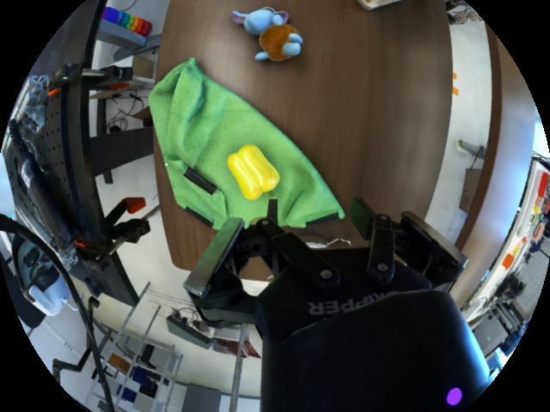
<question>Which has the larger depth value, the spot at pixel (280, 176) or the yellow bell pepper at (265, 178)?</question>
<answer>The spot at pixel (280, 176) is the more distant one.</answer>
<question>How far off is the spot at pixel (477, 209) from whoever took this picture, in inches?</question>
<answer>Its depth is about 4.9 in.</answer>
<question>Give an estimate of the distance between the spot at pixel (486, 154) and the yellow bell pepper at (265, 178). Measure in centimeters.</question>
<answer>I get 24.9 cm.</answer>
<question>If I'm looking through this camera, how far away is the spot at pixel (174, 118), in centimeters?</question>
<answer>It's about 19.4 cm away.</answer>
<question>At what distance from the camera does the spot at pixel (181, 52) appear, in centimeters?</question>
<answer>17.7 cm or so.</answer>
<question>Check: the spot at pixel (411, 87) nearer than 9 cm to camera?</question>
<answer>no</answer>
